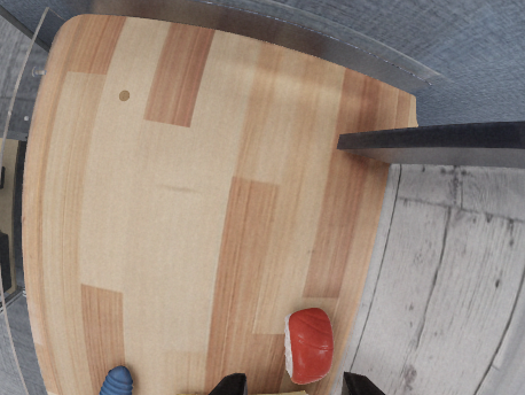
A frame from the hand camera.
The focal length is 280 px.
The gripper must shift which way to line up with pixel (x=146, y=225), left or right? Left.
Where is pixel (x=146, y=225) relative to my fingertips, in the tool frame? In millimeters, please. Left by 88 millimeters; up by 89 millimeters; forward by 17 millimeters.
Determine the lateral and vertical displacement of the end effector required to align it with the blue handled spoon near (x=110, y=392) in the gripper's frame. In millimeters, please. Left by 129 millimeters; down by 32 millimeters.
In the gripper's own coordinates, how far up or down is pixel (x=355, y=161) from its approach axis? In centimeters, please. Up by 13.4 centimeters.
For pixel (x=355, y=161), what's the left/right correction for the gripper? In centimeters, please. Right by 4.3 centimeters.
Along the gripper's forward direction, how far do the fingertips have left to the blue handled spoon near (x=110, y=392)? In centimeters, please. 1.3 centimeters.
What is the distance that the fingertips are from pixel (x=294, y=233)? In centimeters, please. 9.7 centimeters.
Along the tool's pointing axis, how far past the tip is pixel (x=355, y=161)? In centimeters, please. 4.9 centimeters.
